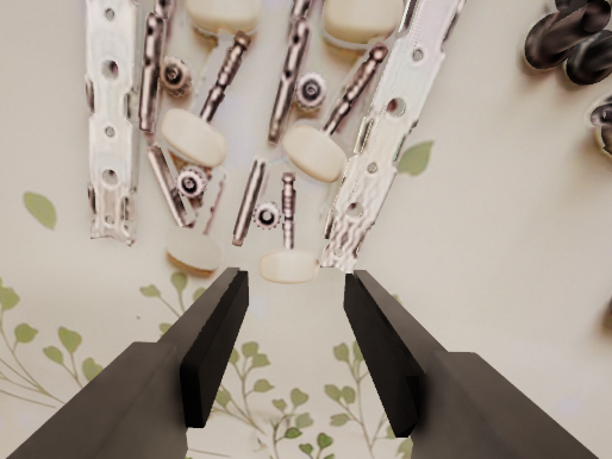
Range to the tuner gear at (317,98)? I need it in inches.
I'd say 3.4 in.
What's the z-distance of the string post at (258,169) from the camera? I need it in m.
Around 0.088 m.
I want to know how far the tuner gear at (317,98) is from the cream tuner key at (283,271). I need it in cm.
Close to 6.0 cm.
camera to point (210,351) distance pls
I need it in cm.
Roughly 4.1 cm from the viewpoint.
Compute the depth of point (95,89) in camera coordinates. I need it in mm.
Estimated at 82 mm.
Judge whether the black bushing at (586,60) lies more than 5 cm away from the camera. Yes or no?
yes
